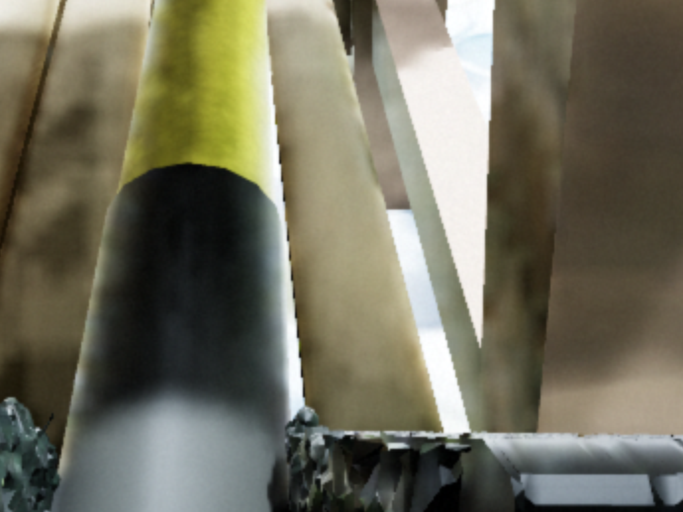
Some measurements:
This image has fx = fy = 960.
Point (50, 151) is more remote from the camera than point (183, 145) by 72 mm.
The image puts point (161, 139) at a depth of 140 mm.
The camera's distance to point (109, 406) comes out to 104 mm.
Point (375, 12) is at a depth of 305 mm.
